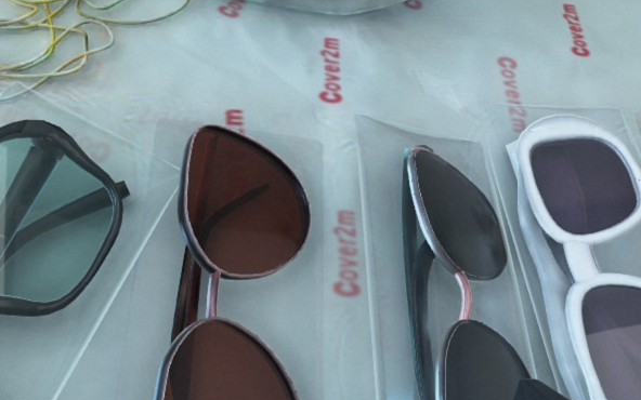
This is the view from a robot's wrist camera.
Depth of the yellow rubber bands at (49, 17) from the viewer (m)? Answer: That's 0.255 meters.
Which object lies further away from the lens, the spot at (43, 20) or the spot at (314, 9)? Answer: The more distant is the spot at (314, 9).
Tell me the distance from the viewpoint to the spot at (355, 2). In m, please. Answer: I'd estimate 0.297 meters.
What's the distance from my viewpoint to the spot at (521, 385) (m)? Answer: It's roughly 0.108 meters from the lens.
